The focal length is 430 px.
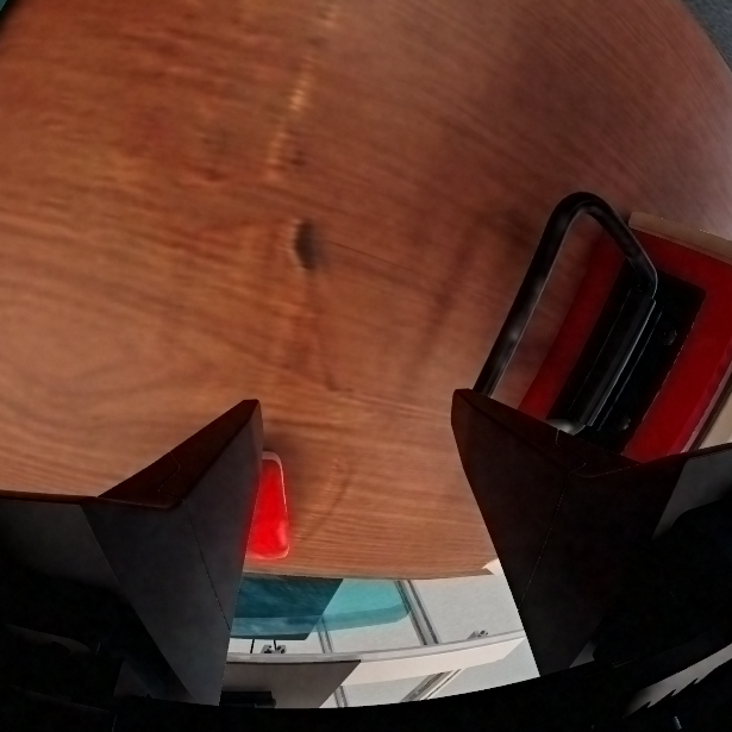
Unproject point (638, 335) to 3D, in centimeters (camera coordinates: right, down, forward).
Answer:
(10.9, -1.3, 15.0)

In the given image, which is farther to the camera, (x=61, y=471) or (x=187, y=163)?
(x=61, y=471)

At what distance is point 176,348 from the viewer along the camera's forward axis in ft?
0.492

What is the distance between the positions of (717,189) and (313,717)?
1.033 ft

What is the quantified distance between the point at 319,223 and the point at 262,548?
5.27 inches

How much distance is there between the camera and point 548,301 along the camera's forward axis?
19.1 cm

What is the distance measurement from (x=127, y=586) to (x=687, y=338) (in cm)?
18.1

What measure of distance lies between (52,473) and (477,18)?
0.258 meters

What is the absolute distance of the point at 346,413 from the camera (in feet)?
0.607

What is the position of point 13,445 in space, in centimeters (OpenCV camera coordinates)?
(-15.3, 3.4, 14.3)

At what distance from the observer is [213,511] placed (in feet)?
0.228

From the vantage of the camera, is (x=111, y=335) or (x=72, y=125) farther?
(x=111, y=335)

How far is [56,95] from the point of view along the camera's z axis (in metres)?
0.097

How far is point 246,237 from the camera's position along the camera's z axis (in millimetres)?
141

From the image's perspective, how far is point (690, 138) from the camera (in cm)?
17.4

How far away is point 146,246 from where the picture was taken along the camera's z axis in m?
0.131
